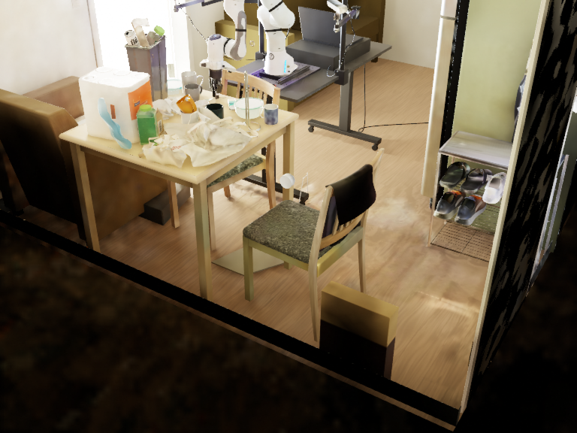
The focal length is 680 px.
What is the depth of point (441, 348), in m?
3.27
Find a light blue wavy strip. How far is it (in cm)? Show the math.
Pixel: (123, 142)
Opposite edges: (100, 97), (125, 149)
Size in the image = sqrt((125 - 100)^2 + (149 - 97)^2) = 58 px
Real size: about 27.5 cm
Depth = focal length * real size / size in the image = 680 * 27.5 / 58 = 322.4 cm
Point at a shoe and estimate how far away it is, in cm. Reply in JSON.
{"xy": [466, 212], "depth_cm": 373.3}
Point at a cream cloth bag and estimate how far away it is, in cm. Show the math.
Pixel: (176, 157)
Opposite edges: (160, 163), (168, 134)
Size in the image = sqrt((168 - 160)^2 + (163 - 134)^2) = 30 px
Real size: about 13.8 cm
Depth = focal length * real size / size in the image = 680 * 13.8 / 30 = 312.8 cm
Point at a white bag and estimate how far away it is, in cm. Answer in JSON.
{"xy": [219, 140], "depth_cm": 327.4}
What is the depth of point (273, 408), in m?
2.98
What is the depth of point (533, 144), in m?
2.50
